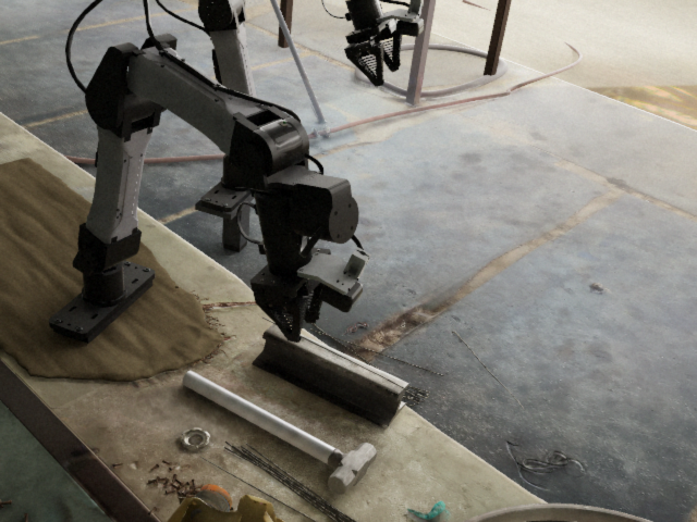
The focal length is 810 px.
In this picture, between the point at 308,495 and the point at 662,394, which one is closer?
the point at 308,495

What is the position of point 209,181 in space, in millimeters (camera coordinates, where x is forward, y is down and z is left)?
(2001, -197, 342)

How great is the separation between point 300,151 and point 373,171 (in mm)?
1193

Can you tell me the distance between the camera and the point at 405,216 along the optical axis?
1952 mm

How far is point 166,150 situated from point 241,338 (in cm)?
94.9

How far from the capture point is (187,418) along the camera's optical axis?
3.750 ft

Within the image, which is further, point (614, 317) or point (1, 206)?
point (614, 317)

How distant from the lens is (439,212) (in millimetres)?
1987

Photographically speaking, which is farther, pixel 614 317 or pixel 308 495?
pixel 614 317

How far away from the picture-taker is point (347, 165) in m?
2.15

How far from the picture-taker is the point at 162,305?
1.35m

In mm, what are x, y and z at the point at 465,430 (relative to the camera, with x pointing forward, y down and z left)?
(1364, 284, -197)

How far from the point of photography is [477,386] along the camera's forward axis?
4.794 feet

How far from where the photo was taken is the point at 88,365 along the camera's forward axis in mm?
1200

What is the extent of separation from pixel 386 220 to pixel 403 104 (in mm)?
736

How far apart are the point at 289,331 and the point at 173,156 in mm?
1169

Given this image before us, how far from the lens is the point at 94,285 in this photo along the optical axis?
1263 millimetres
